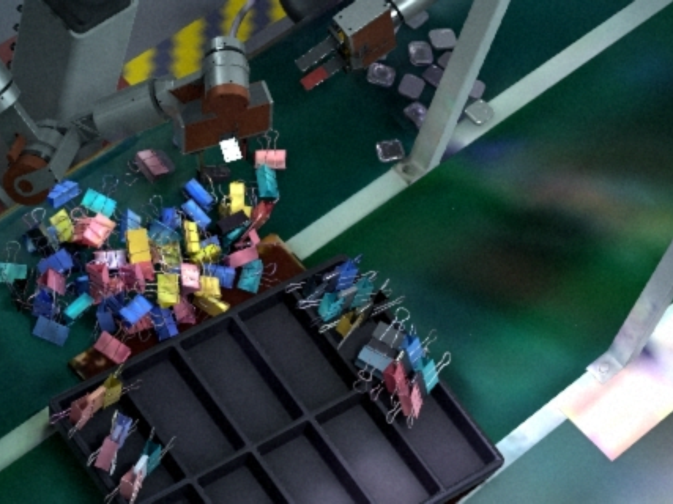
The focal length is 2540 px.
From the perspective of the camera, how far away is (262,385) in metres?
4.03

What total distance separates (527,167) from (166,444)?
90.4 centimetres

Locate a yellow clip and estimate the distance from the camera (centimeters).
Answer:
(137, 248), 406.1 centimeters

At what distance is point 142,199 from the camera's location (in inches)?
165.46

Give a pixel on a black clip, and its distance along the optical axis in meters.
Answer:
(32,233), 4.076 meters

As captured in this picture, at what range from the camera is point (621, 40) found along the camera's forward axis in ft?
15.16

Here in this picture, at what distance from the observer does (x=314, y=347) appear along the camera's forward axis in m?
4.09

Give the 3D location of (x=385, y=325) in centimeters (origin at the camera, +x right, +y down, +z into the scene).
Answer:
(7.8, 11.7, 406.2)

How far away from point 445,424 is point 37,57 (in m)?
0.94

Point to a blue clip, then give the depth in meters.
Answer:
(134, 315), 4.003 meters

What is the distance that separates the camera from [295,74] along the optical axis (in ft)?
14.47

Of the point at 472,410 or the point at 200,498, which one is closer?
the point at 200,498

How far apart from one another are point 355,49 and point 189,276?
0.45 metres

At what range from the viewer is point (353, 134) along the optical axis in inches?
172.01

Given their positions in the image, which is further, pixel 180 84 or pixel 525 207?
pixel 525 207

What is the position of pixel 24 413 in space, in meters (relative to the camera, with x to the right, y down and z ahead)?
(-0.484, 0.250, 3.940)

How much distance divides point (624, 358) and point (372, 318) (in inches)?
16.83

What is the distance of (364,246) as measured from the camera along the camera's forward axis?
4253 mm

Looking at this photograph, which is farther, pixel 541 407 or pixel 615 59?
pixel 615 59

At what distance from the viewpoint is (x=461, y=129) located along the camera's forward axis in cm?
442.5
